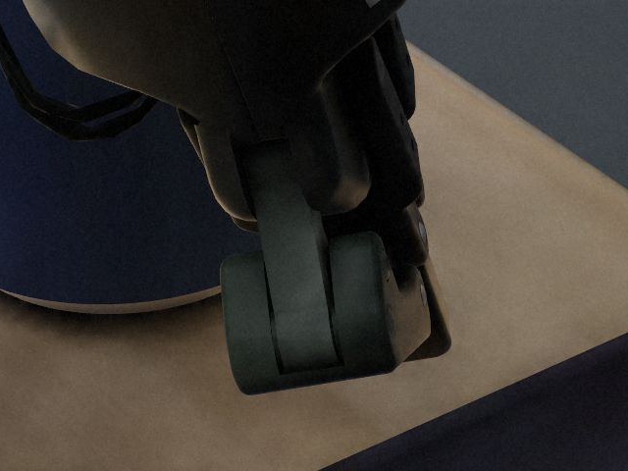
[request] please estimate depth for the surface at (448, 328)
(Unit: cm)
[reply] Around 60.2 cm
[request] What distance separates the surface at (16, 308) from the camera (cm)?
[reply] Around 66.7 cm
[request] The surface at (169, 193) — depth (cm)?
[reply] Around 63.9 cm
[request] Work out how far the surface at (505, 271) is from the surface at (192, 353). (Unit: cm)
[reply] Around 7.3 cm
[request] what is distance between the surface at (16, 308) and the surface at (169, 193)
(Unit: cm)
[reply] Around 5.1 cm
